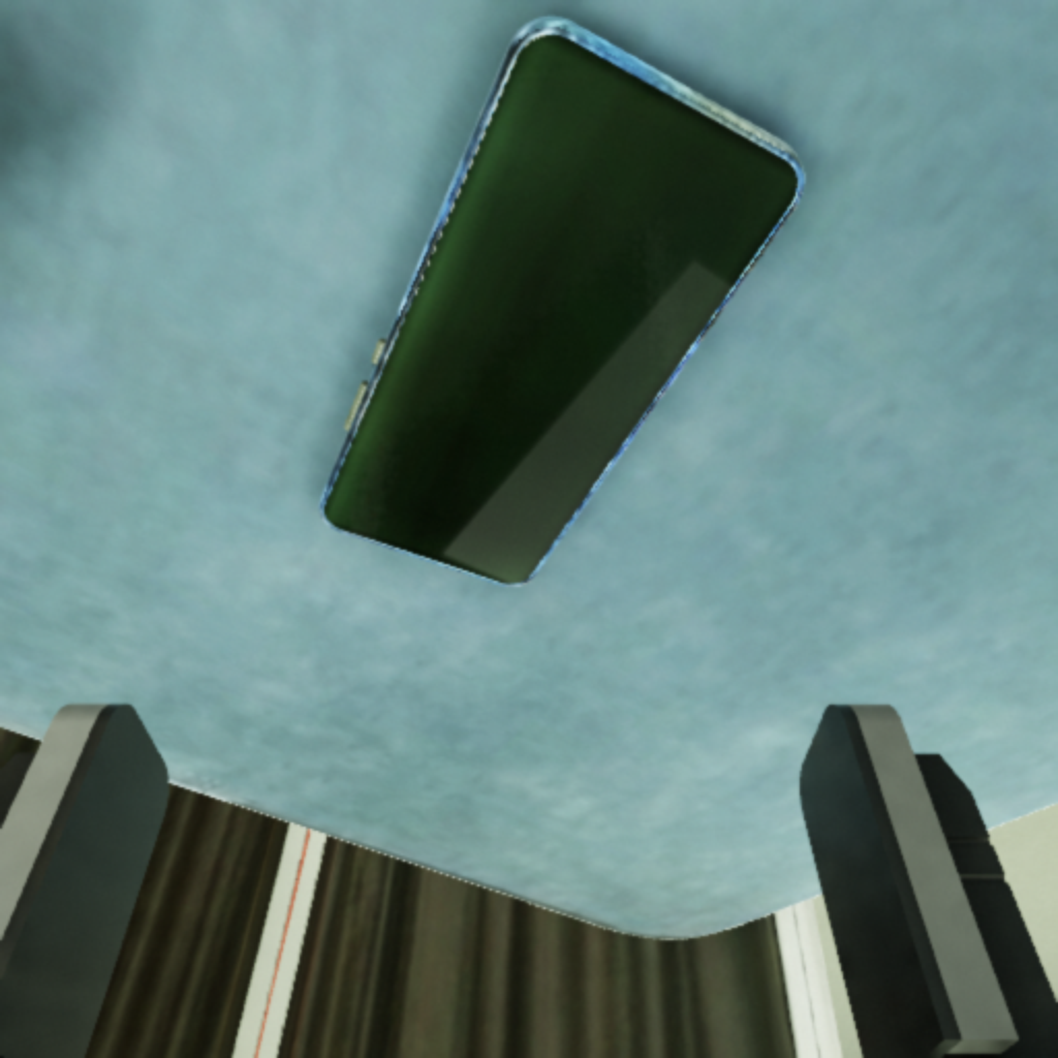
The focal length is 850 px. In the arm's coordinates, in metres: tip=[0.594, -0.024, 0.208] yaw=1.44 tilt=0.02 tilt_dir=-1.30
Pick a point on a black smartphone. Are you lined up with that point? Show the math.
Black smartphone: at (587, 184)
Where the gripper would land: (512, 247)
Gap right in the image ≈ 0.017 m
Gap up in the image ≈ 0.015 m
Image right, in the arm's axes = (cos(yaw), sin(yaw)) = (cos(1.44), sin(1.44)) = (0.130, 0.991)
Image up, in the arm's axes = (-sin(yaw), cos(yaw)) = (-0.991, 0.130)
Move = gap right * image right + gap up * image up = 0.017 * (0.130, 0.991) + 0.015 * (-0.991, 0.130) = (-0.013, 0.019) m
New position = tip + move = (0.594, -0.024) + (-0.013, 0.019) = (0.581, -0.005) m
Distance to move = sqrt((-0.013)^2 + 0.019^2) = 0.023 m
Lined up (within 0.02 m)? 0.023 >= 0.02, so no
